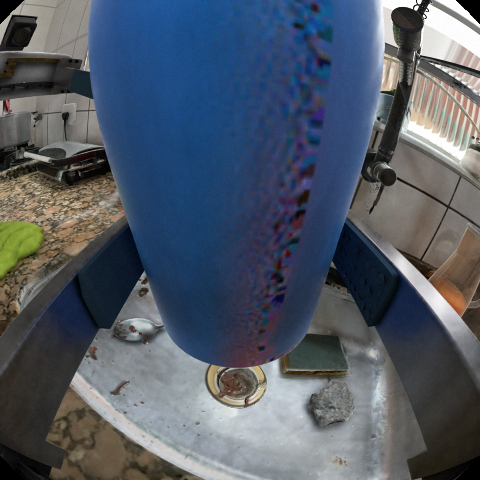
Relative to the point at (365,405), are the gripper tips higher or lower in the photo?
Higher.

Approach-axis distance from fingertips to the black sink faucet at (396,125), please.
0.19 meters.

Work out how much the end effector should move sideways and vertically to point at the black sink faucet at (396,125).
Right 0.21 meters, then up 0.07 meters.

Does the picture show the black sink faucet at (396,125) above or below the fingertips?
Above.

